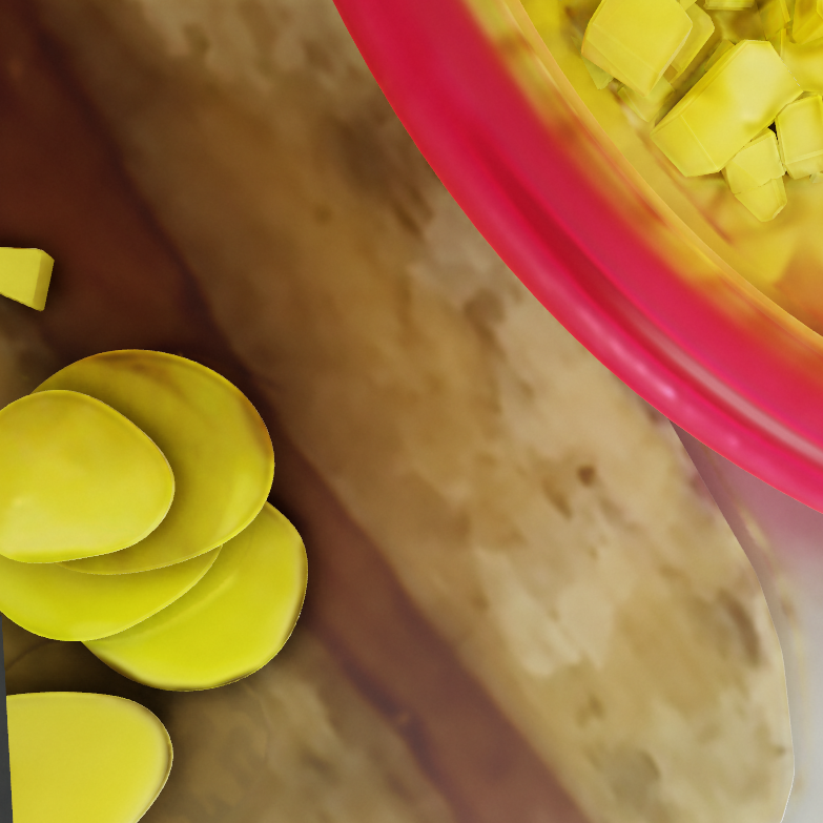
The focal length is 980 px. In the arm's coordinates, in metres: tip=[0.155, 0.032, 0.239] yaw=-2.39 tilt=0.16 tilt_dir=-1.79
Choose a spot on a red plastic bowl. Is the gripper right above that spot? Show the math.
Red plastic bowl: at (628, 295)
Where the gripper would land: (364, 572)
Error right in the picture ≈ 0.040 m
Error up in the picture ≈ 0.053 m
Picture right, in the arm's axes = (cos(yaw), sin(yaw)) = (cos(-2.39), sin(-2.39)) = (-0.731, -0.683)
Picture up, in the arm's axes = (-sin(yaw), cos(yaw)) = (0.683, -0.731)
Move = error right × picture right + error up × picture up = 0.040 × (-0.731, -0.683) + 0.053 × (0.683, -0.731) = (0.007, -0.066) m
Goal = tip + move = (0.155, 0.032) + (0.007, -0.066) = (0.162, -0.034) m
Length of the move = √(0.007² + (-0.066)²) = 0.066 m
Lined up (within 0.02 m)? 0.066 ≥ 0.02, so no
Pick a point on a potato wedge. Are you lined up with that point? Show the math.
Potato wedge: at (9, 268)
Where the gripper would land: (364, 572)
Error right in the picture ≈ -0.078 m
Error up in the picture ≈ 0.072 m
Picture right, in the arm's axes = (cos(yaw), sin(yaw)) = (cos(-2.39), sin(-2.39)) = (-0.731, -0.683)
Picture up, in the arm's axes = (-sin(yaw), cos(yaw)) = (0.683, -0.731)
Move = error right × picture right + error up × picture up = -0.078 × (-0.731, -0.683) + 0.072 × (0.683, -0.731) = (0.106, 0.001) m
Goal = tip + move = (0.155, 0.032) + (0.106, 0.001) = (0.261, 0.033) m
Length of the move = √(0.106² + 0.001²) = 0.106 m
Lined up (within 0.02 m)? 0.106 ≥ 0.02, so no
